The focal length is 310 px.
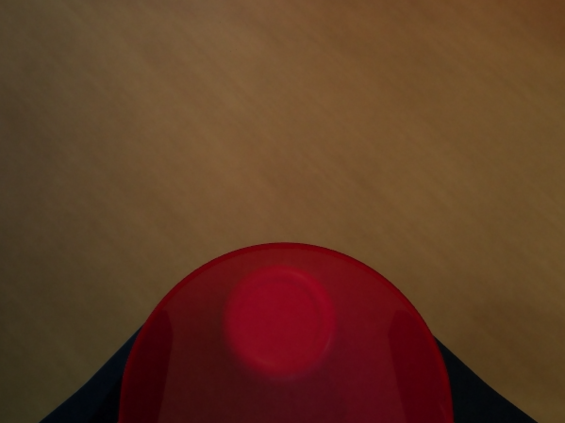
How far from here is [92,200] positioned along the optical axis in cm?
23.2

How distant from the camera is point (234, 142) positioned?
0.239 m

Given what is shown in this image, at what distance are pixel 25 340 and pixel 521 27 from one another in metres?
0.448

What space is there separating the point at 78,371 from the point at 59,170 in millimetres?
151

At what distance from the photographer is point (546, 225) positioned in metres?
0.245

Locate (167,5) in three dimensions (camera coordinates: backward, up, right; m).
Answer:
(-0.244, 0.164, -0.092)

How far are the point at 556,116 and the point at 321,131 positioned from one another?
0.183m

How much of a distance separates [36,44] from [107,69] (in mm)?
60

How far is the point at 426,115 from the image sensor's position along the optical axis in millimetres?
247

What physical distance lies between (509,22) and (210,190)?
270 millimetres

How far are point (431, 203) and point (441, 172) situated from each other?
25mm

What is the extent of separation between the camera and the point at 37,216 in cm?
23.0

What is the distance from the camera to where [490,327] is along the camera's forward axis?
0.782 ft

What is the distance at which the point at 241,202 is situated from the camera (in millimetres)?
237

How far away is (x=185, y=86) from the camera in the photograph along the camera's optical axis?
241 mm

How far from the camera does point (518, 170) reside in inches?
9.72

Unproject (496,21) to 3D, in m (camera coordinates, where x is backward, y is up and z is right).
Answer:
(-0.254, 0.150, 0.168)

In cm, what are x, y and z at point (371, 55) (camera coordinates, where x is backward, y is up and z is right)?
(-24.8, 12.3, 6.9)
